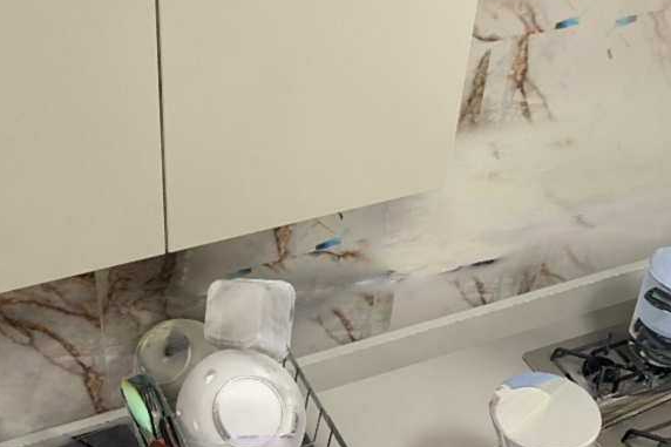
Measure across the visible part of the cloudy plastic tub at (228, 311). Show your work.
Physical size ≈ 12.5 cm
Edges: (245, 351), (253, 279)
Size in the image = √((253 - 245)² + (351 - 279)²) = 72 px
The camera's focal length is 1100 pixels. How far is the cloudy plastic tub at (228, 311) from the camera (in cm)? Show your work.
Depth = focal length · physical size / size in the image = 1100 · 12.5 / 72 = 191.0 cm
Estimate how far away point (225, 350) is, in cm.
190.9
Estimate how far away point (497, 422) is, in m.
1.908
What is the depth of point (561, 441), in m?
1.879
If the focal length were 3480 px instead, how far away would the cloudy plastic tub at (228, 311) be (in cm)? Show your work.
Depth = focal length · physical size / size in the image = 3480 · 12.5 / 72 = 604.2 cm
